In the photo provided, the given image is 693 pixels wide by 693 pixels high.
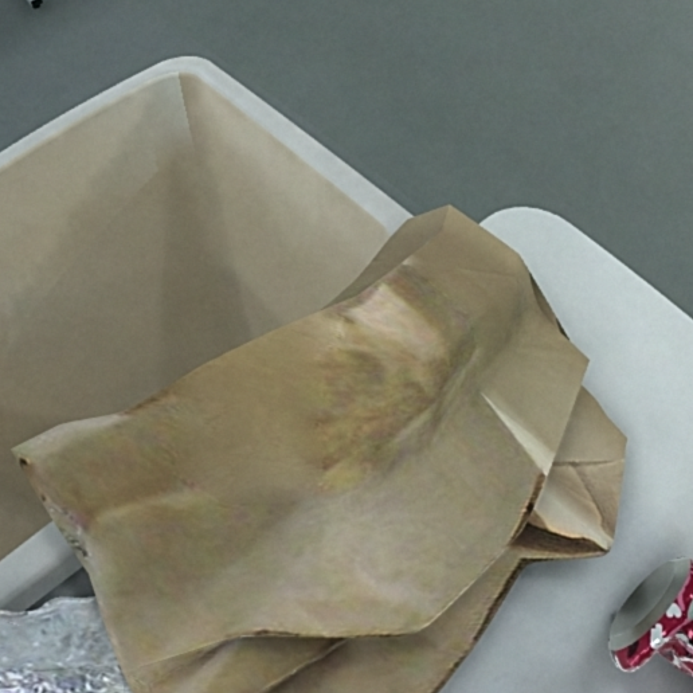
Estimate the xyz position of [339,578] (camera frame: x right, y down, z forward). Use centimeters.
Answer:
(-0.4, 9.3, 22.4)

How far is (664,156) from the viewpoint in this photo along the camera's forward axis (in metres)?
1.478

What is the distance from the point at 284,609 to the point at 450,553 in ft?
0.236

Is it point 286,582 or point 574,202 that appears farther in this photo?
point 574,202

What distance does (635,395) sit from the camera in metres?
0.318

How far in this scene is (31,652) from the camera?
22.7 cm

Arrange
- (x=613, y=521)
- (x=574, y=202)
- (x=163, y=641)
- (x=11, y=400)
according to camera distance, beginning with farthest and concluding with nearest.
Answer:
(x=574, y=202), (x=11, y=400), (x=613, y=521), (x=163, y=641)

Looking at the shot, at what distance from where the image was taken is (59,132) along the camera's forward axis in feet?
1.361

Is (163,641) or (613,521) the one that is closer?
(163,641)

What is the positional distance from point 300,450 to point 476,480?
0.078m

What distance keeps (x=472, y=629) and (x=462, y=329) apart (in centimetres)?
14.1

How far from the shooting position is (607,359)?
1.084ft

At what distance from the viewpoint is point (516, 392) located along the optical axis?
276 mm

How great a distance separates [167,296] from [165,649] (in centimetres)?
46.3

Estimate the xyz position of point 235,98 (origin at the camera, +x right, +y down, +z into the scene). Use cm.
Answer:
(-8.8, -18.8, 41.9)

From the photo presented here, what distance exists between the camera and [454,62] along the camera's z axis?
1.696m

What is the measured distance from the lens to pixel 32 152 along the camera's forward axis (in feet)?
1.340
